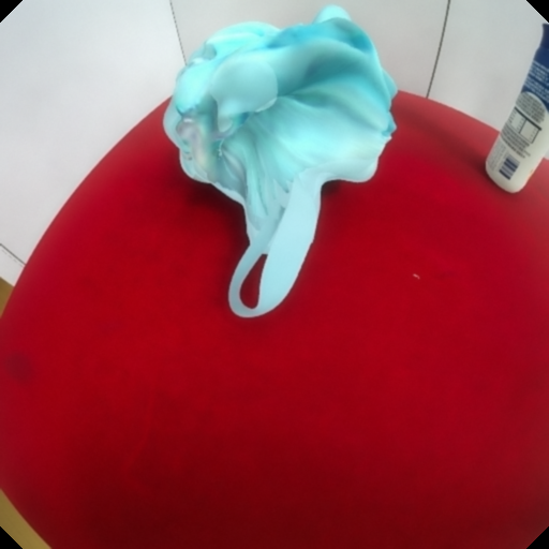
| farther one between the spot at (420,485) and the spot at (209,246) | the spot at (209,246) |
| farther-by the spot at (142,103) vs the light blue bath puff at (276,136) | 18 cm |
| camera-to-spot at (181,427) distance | 11 cm |
